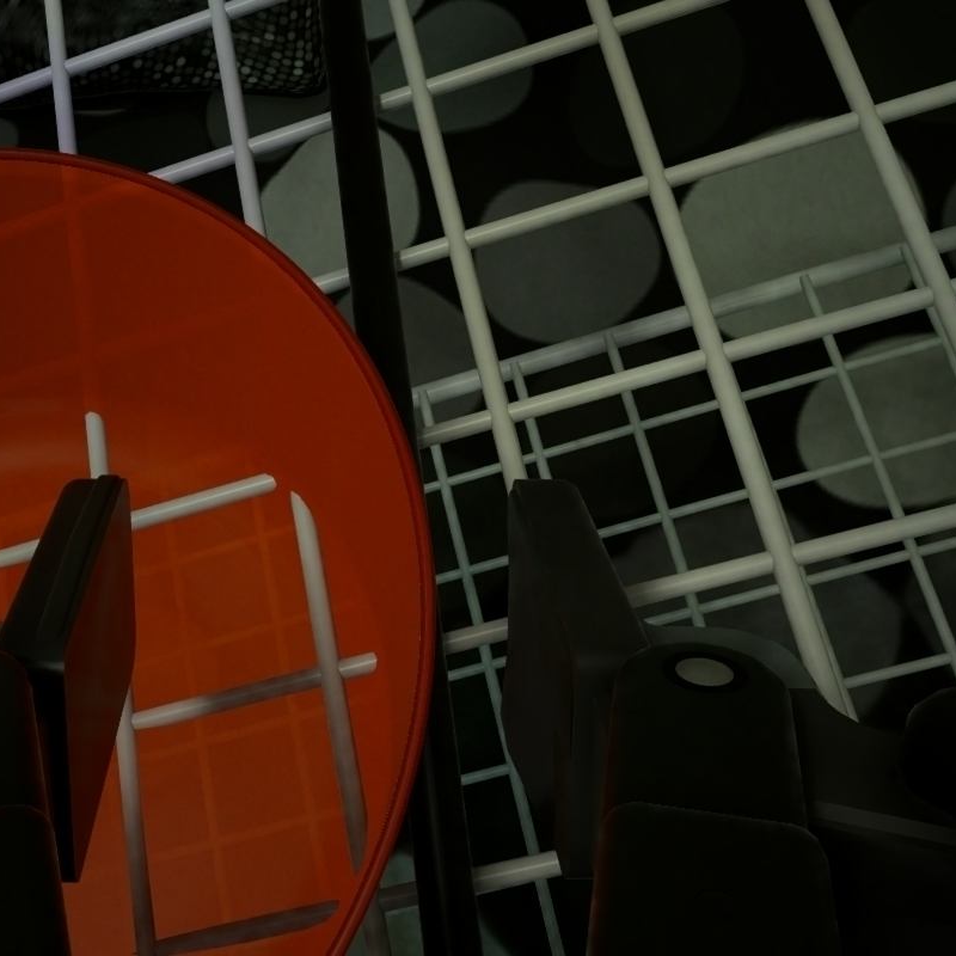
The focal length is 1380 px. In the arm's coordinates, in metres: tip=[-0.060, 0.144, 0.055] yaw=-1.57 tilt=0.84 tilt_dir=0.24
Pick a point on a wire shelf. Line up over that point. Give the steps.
Wire shelf: at (604, 28)
Spot straight below the gripper: (371, 631)
Offset right in the image ≈ 0.034 m
Offset up in the image ≈ 0.084 m
Image right, in the arm's axes = (cos(yaw), sin(yaw)) = (cos(-1.57), sin(-1.57)) = (0.001, -1.000)
Image up, in the arm's axes = (-sin(yaw), cos(yaw)) = (1.000, 0.001)
Move = offset right × image right + offset up × image up = 0.034 × (0.001, -1.000) + 0.084 × (1.000, 0.001) = (0.084, -0.034) m
New position = tip + move = (-0.060, 0.144) + (0.084, -0.034) = (0.024, 0.110) m
Length of the move = √(0.084² + (-0.034)²) = 0.091 m
Lined up before the move (within 0.02 m)? 0.091 ≥ 0.02, so no
